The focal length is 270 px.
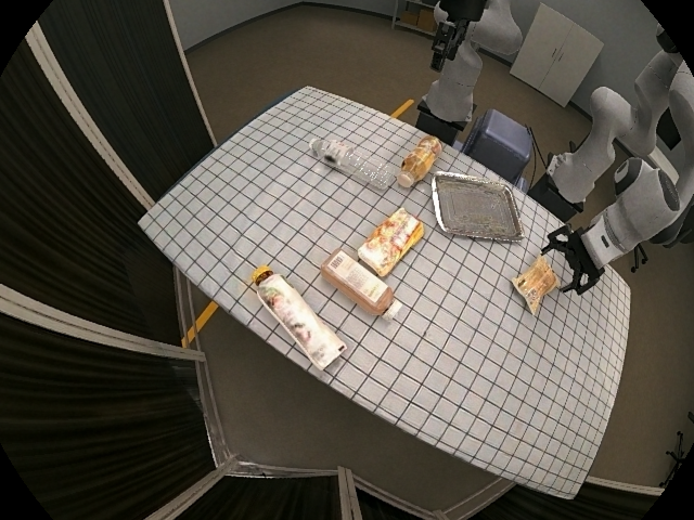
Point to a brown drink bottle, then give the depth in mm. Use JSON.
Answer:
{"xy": [358, 287], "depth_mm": 468}

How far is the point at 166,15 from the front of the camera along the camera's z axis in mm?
550

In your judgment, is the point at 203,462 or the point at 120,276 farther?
the point at 203,462

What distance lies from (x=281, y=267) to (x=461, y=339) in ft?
1.284

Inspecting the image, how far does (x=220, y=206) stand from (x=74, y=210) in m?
0.451

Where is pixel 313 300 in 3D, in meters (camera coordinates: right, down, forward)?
(-0.063, 0.078, 0.510)

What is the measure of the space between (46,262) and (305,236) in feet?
2.051

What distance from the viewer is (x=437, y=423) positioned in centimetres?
42.5

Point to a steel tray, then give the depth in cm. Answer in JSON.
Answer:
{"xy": [482, 207], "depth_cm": 62.4}

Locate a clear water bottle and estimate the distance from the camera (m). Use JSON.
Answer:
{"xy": [354, 166], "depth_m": 0.593}

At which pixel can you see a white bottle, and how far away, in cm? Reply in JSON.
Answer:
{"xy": [312, 341], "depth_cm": 41.9}

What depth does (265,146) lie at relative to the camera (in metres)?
0.668

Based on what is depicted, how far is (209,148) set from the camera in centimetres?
123.5

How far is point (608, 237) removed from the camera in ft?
0.970

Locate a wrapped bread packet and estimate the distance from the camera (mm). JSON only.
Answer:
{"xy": [537, 275], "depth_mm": 525}

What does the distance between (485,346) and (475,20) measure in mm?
609

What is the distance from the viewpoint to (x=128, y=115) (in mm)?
646

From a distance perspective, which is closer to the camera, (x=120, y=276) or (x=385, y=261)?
(x=385, y=261)

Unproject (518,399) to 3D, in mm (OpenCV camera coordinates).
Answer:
(366, 297, 442)

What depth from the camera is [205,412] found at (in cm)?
88.7

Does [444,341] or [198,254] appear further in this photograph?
[198,254]

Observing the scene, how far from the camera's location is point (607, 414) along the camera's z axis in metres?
0.407

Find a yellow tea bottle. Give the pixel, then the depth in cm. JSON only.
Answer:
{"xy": [432, 147], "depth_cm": 61.7}
